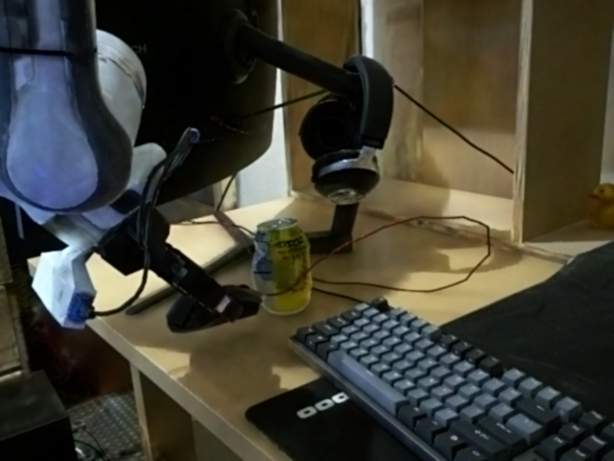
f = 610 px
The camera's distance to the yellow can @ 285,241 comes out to 76.4 cm.
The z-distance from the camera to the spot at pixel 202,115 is 90.9 cm.
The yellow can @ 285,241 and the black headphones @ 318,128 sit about 30.3 cm from each other.
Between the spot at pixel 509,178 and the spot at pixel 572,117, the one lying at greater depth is the spot at pixel 509,178.
